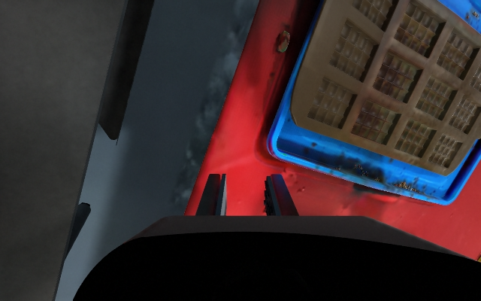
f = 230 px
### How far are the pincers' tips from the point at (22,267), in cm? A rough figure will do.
18 cm

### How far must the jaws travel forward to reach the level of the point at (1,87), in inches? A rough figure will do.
1 in

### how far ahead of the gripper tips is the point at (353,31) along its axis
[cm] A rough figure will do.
5 cm

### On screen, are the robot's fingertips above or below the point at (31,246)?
above

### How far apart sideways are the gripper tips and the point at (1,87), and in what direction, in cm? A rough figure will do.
14 cm to the left

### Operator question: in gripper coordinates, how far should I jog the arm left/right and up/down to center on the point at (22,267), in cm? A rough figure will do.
16 cm to the left, 7 cm down

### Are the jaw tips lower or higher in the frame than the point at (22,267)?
higher

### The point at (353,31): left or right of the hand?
right

